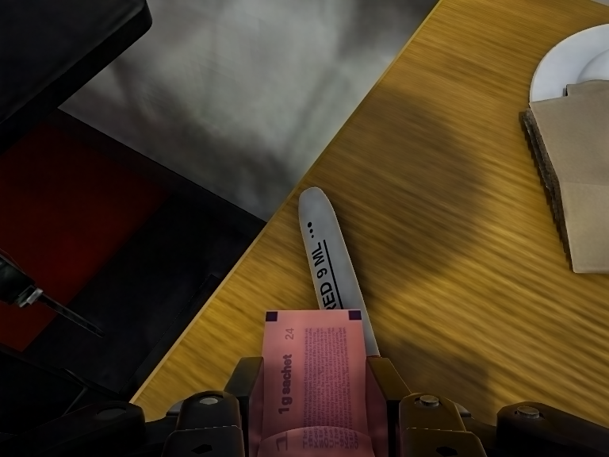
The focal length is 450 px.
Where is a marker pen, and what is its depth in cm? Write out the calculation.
Location: (315, 228)
Edge pixels: (313, 282), (353, 269)
Size in pixels = √((353 − 313)² + (282 − 269)²) = 42 px
Physical size ≈ 1.9 cm
Depth = focal length × physical size / size in pixels = 450 × 1.9 / 42 = 20.4 cm
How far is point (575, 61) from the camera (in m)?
0.279
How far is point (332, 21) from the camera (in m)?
0.496
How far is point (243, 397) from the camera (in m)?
0.103
